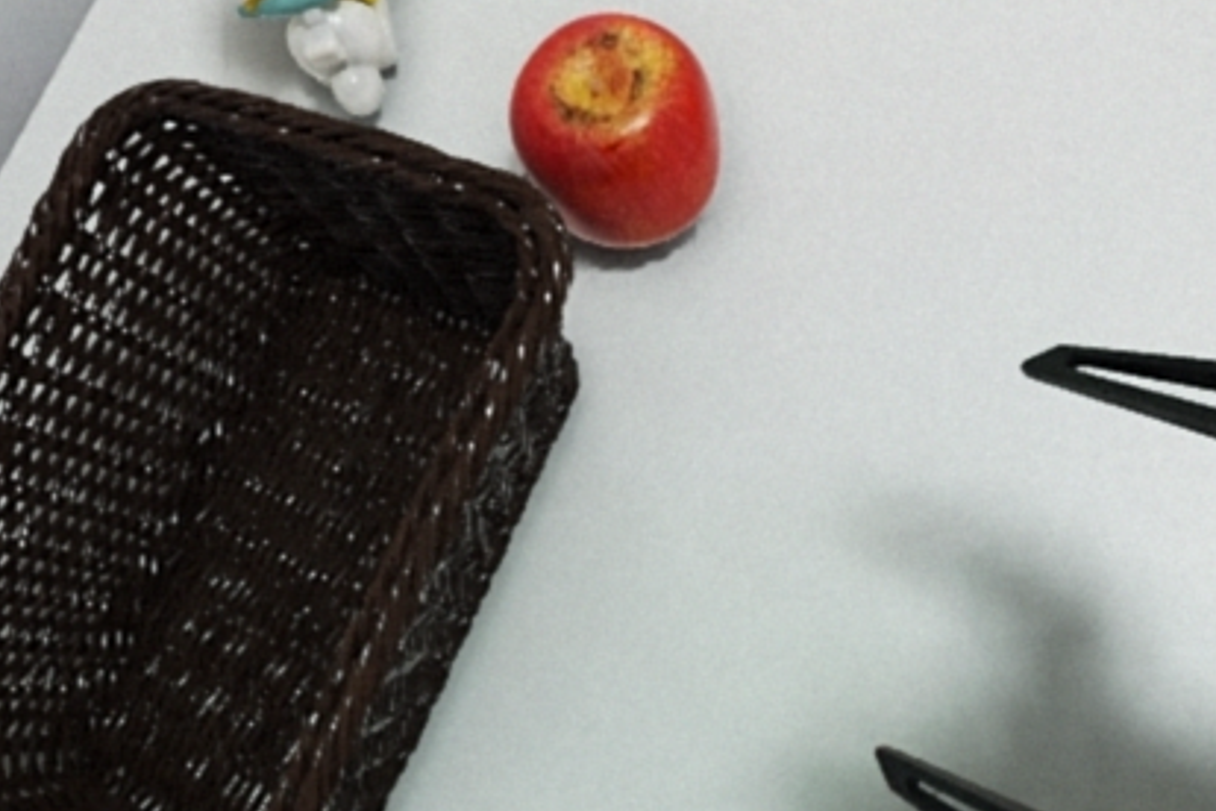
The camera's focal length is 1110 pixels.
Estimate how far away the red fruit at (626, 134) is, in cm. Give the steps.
Real span ≈ 8.0 cm
Endpoints: (548, 35), (693, 219)
Span in the image = sqrt((693 - 548)^2 + (219 - 35)^2) = 234 px
Distance from the camera = focal length * real span / span in the image = 1110 * 8.0 / 234 = 37.9 cm
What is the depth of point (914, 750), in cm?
39.0
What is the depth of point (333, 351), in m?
0.450
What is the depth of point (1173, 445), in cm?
38.8
